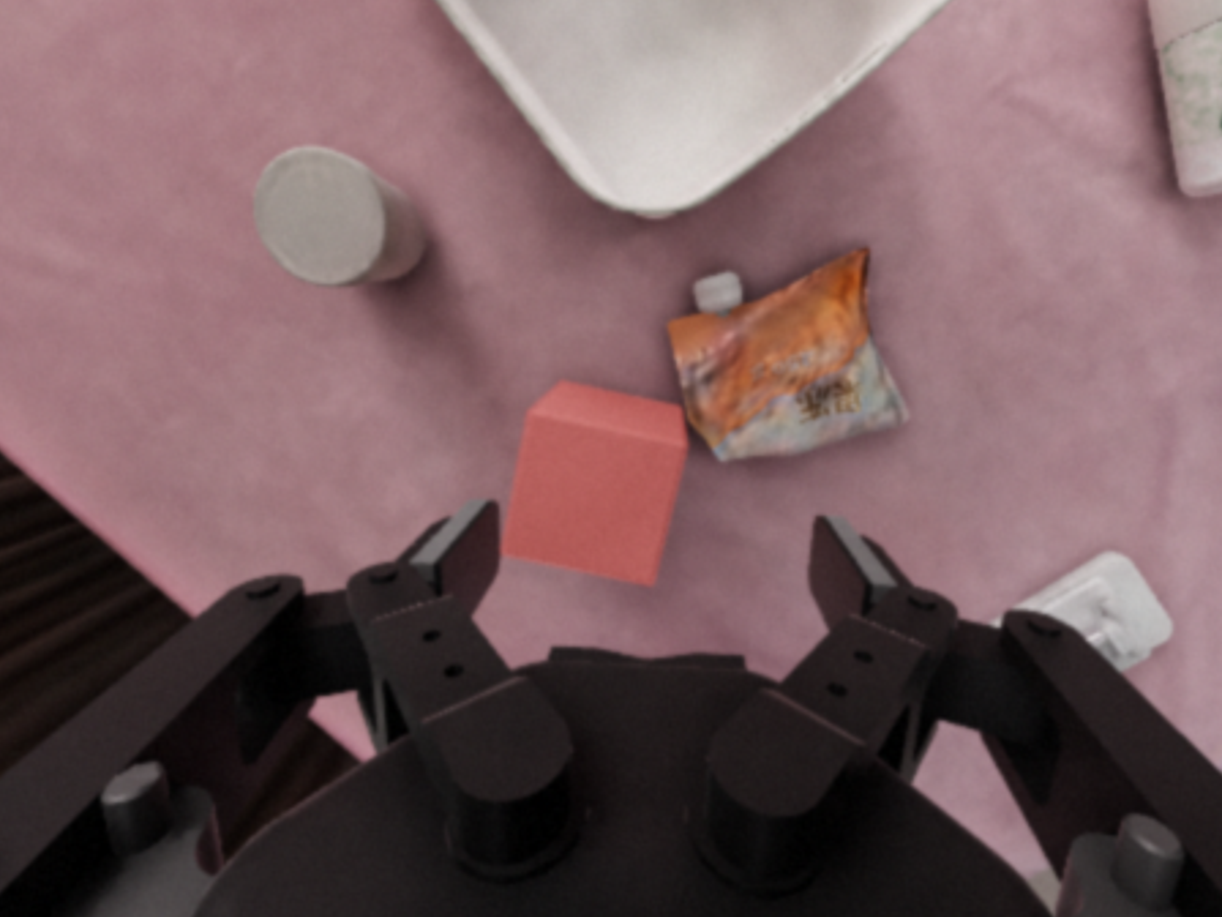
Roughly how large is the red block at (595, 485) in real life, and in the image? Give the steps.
Physical size ~ 9.2 cm
Endpoints: (578, 571), (615, 390)
Apparent size = sqrt((615 - 578)**2 + (571 - 390)**2) = 185 px
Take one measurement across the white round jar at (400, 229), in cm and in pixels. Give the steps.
Physical size ~ 3.9 cm
Endpoints: (397, 278), (403, 193)
Apparent size = sqrt((403 - 397)**2 + (278 - 193)**2) = 85 px
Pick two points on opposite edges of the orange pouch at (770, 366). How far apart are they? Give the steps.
Physical size ~ 9.9 cm
Endpoints: (682, 390), (872, 339)
Apparent size = sqrt((872 - 682)**2 + (390 - 339)**2) = 197 px
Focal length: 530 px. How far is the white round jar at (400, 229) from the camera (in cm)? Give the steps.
Distance from the camera = focal length * physical size / apparent size = 530 * 3.9 / 85 = 24.3 cm
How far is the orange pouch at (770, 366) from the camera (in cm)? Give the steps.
Distance from the camera = focal length * physical size / apparent size = 530 * 9.9 / 197 = 26.6 cm
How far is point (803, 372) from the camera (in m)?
0.255
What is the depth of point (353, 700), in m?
0.340
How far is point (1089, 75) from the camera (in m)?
0.255
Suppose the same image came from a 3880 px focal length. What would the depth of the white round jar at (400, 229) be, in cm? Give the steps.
Distance from the camera = focal length * physical size / apparent size = 3880 * 3.9 / 85 = 178.0 cm
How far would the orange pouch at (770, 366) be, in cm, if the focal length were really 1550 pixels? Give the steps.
Distance from the camera = focal length * physical size / apparent size = 1550 * 9.9 / 197 = 77.9 cm
